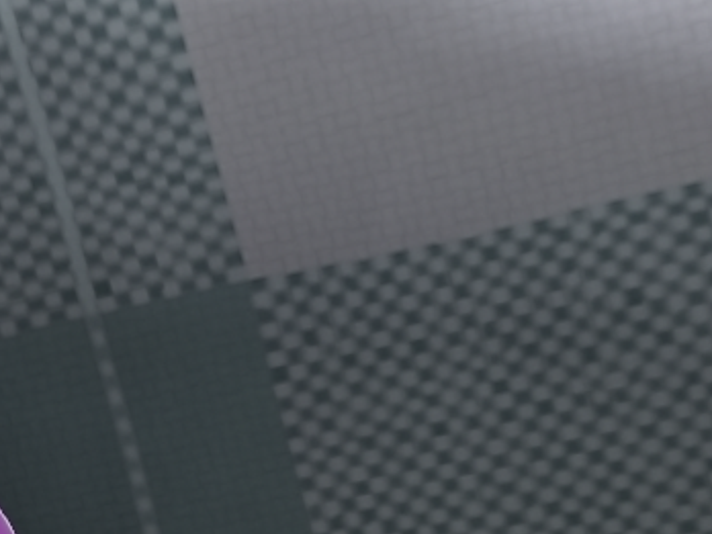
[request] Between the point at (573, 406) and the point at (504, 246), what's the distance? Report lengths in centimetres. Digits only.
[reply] 1.4
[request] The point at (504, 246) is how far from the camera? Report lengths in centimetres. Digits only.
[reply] 14.3
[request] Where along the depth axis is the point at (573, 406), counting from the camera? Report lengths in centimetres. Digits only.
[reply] 14.6
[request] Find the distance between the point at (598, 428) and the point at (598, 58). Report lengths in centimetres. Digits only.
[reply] 2.9
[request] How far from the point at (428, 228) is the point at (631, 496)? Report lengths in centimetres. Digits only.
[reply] 2.7
